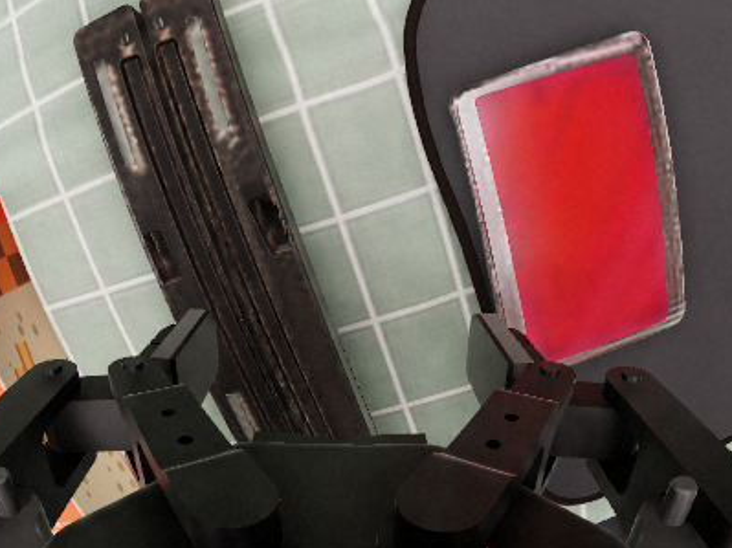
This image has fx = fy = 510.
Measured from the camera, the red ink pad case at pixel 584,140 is 17.5 centimeters away.
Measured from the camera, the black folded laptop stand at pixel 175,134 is 17.5 centimeters away.
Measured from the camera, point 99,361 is 22.6 centimeters away.
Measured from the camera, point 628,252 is 19.0 centimeters away.
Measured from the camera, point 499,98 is 17.0 centimeters away.
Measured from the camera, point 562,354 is 20.6 centimeters away.
